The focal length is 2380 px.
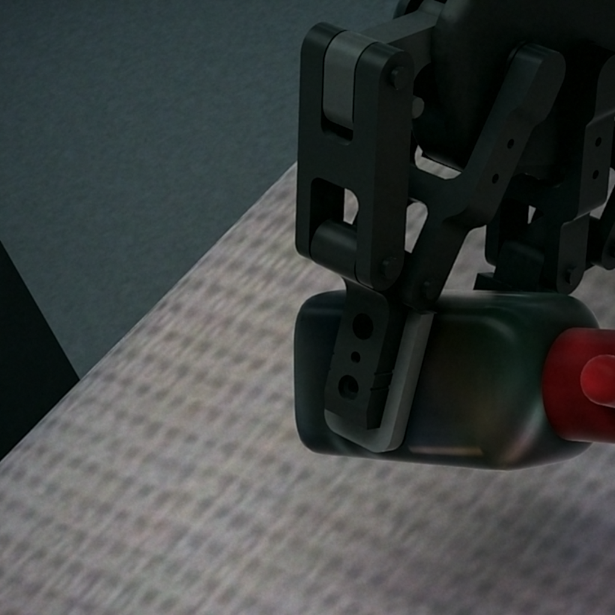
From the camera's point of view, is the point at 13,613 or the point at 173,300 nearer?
the point at 13,613

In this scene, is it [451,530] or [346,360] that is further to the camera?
[451,530]

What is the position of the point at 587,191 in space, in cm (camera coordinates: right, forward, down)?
(7.0, 59.6, -2.9)

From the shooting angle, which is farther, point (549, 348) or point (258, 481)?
point (258, 481)

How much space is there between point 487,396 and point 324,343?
0.051 m

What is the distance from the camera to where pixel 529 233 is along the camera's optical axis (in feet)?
2.038

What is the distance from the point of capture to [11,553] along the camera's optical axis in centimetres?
73.6

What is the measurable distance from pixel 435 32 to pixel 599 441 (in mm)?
106

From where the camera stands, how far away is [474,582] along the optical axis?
0.662 m

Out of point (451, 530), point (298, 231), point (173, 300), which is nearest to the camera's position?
point (298, 231)

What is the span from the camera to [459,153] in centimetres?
56.7

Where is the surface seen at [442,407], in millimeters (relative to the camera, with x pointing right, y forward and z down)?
(33, 577, 24)

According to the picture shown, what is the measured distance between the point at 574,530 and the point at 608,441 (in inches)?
3.95

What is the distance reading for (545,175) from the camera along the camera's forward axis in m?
0.593

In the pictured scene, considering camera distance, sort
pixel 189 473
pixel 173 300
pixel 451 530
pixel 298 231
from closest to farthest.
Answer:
pixel 298 231, pixel 451 530, pixel 189 473, pixel 173 300

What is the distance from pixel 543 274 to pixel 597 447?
0.089m

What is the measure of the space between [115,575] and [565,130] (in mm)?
213

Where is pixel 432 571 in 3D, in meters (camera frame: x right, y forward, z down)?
(0.035, 0.670, 0.074)

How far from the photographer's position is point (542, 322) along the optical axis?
0.572 metres

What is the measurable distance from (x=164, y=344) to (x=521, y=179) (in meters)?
0.209

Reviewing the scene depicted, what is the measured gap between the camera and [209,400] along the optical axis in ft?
2.480

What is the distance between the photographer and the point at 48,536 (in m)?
0.736

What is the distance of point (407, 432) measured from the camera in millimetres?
585
